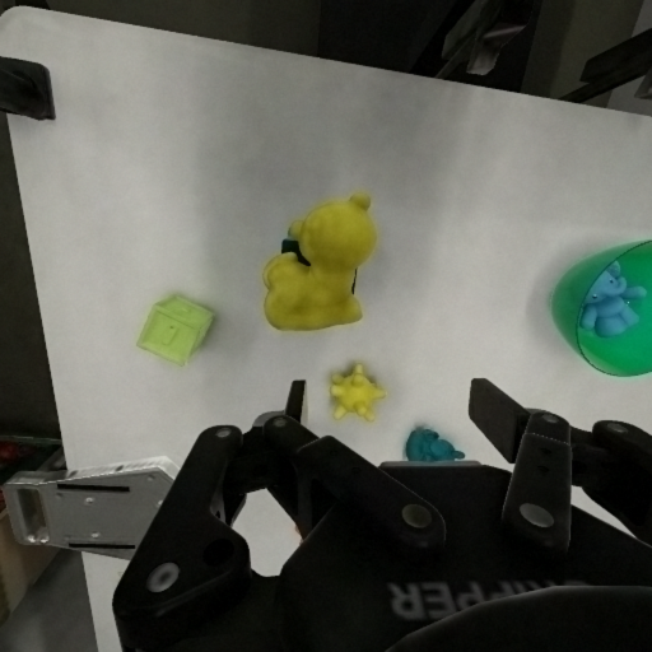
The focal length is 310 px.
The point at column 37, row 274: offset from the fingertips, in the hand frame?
The point at column 37, row 274 is 0.364 metres to the left, 0.041 metres up and 0.216 metres forward.

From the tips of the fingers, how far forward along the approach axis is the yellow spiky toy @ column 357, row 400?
Still 0.189 metres.

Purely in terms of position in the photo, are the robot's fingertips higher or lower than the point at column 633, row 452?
The robot's fingertips are higher in the photo.

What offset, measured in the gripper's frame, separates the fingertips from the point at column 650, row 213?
0.361 metres to the right, 0.111 metres up and 0.241 metres forward to get there.

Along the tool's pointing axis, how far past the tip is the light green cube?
0.174 metres along the approach axis.

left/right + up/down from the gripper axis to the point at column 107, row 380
Aligning the claw with the point at column 107, row 380 in the end effector's frame takes 0.315 metres to the left and 0.097 metres down.

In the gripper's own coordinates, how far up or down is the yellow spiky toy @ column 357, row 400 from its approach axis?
For the arm to point straight at the yellow spiky toy @ column 357, row 400, its up/down shift in the gripper's own frame is 0.108 metres down.

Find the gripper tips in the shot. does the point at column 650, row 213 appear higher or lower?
In the shot, the point at column 650, row 213 appears higher than the gripper tips.

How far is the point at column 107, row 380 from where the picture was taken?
Approximately 0.411 metres.

